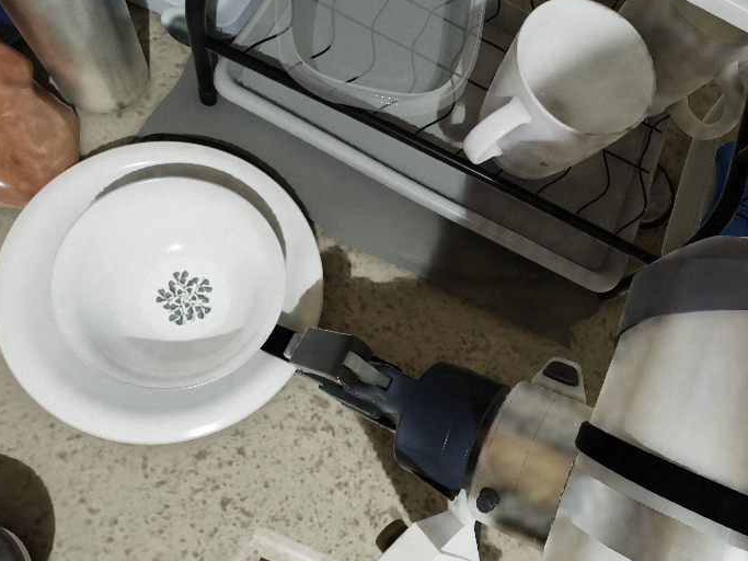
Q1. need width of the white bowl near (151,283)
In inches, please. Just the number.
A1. 6.0

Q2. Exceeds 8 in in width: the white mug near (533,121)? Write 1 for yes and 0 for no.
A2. 0

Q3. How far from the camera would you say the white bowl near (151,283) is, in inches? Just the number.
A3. 17.0

